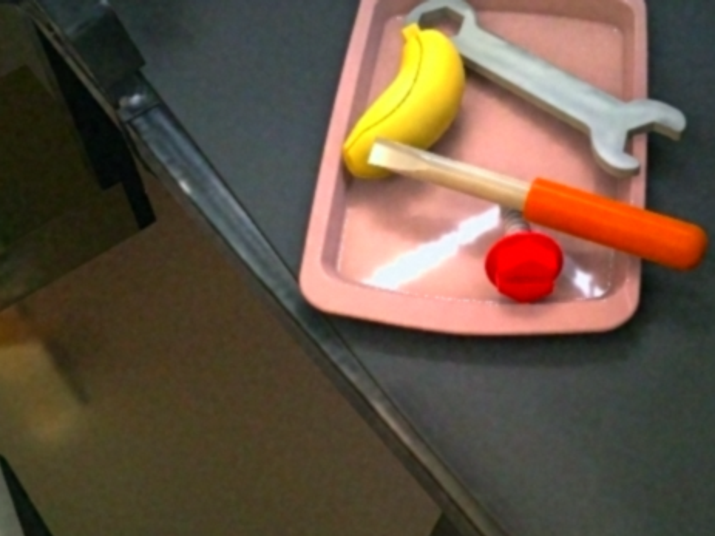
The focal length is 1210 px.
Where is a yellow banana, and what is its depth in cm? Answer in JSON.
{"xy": [400, 119], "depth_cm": 55.8}
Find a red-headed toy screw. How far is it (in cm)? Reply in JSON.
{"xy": [524, 264], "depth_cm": 51.1}
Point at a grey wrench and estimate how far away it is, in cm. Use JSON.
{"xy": [601, 124], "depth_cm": 57.1}
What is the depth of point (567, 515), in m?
0.477
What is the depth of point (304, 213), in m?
0.573
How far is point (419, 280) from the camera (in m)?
0.544
